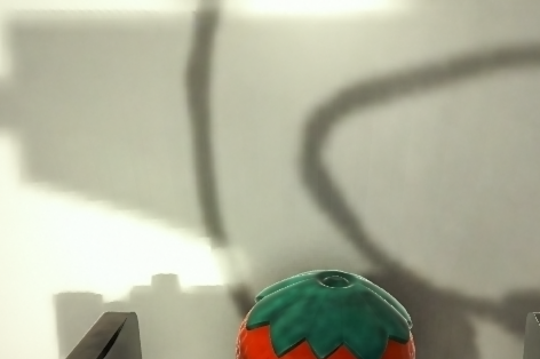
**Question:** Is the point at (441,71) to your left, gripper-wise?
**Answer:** no

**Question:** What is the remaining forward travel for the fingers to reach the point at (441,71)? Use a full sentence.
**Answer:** The forward distance from the fingertips along the approach axis to the point at (441,71) is 2.6 centimetres.

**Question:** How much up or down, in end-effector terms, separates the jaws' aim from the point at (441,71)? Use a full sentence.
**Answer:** According to the wrist camera, the point at (441,71) sits relative to the claw's center line at 5.9 centimetres up.

